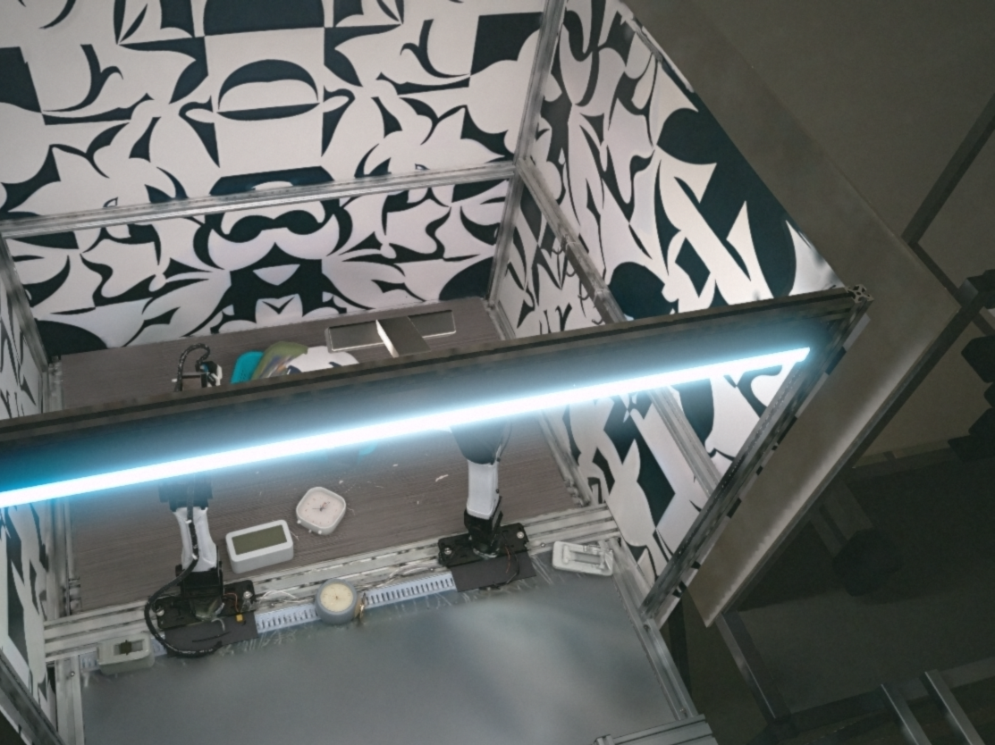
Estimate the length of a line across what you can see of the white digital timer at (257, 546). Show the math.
Real span ≈ 13.4 cm
Opposite edges: (228, 554), (291, 537)
Span in pixels = √((291 − 228)² + (554 − 537)²) = 65 px
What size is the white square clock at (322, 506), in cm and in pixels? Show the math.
Real span ≈ 10.0 cm
Opposite edges: (308, 528), (332, 492)
Span in pixels = √((332 − 308)² + (528 − 492)²) = 43 px
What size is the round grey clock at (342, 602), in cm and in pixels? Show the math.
Real span ≈ 10.2 cm
Opposite edges: (314, 602), (364, 602)
Span in pixels = 364 − 314 = 50 px
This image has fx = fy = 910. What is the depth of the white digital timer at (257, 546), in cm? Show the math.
Distance from the camera = focal length × real span / span in pixels = 910 × 13.4 / 65 = 187.6 cm
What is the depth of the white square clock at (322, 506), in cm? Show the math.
Distance from the camera = focal length × real span / span in pixels = 910 × 10.0 / 43 = 211.6 cm
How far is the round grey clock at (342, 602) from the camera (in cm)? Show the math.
Distance from the camera = focal length × real span / span in pixels = 910 × 10.2 / 50 = 185.6 cm
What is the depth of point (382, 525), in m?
2.039
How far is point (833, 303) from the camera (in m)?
1.173
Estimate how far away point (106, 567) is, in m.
1.917
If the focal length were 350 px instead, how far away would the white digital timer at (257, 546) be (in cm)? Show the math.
Distance from the camera = focal length × real span / span in pixels = 350 × 13.4 / 65 = 72.2 cm
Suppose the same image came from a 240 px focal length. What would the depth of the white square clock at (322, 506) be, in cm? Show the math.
Distance from the camera = focal length × real span / span in pixels = 240 × 10.0 / 43 = 55.8 cm
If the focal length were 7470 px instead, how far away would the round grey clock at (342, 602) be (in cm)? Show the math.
Distance from the camera = focal length × real span / span in pixels = 7470 × 10.2 / 50 = 1523.9 cm
